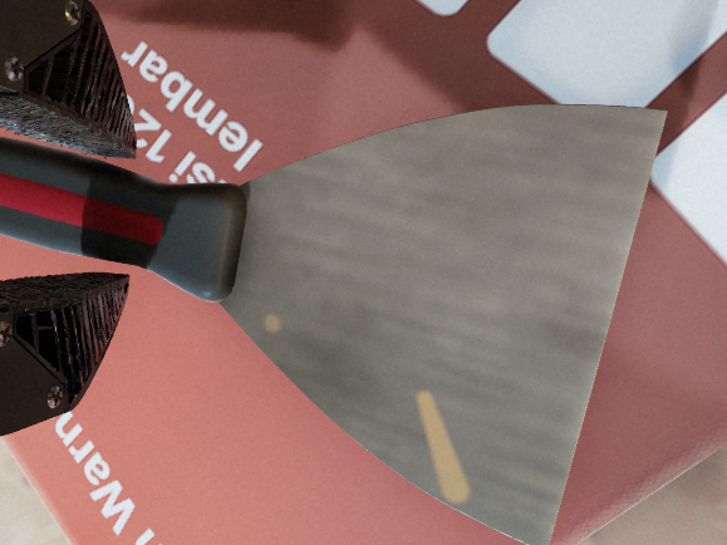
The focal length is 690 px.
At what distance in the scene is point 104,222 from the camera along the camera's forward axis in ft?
0.609

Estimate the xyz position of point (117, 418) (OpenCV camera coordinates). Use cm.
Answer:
(-9.2, 5.5, 25.5)

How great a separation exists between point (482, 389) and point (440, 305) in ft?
0.071

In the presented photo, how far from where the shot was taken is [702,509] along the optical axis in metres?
0.208

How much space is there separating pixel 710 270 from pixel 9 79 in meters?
0.168

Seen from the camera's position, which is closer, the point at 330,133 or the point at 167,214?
the point at 167,214

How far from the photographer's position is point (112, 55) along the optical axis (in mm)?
167

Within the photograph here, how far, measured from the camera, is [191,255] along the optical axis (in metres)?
0.177

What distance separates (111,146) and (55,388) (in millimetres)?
65

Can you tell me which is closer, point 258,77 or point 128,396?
point 258,77

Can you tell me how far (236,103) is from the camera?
0.229 metres

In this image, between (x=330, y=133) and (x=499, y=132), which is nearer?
(x=499, y=132)

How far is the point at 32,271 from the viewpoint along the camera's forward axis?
26.5cm

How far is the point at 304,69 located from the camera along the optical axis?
21.9cm

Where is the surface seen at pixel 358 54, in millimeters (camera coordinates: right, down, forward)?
(-2, -66, 213)

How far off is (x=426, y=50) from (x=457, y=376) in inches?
3.91

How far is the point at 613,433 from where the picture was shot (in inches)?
7.60

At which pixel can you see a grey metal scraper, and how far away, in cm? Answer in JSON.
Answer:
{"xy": [401, 323], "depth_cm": 16.6}
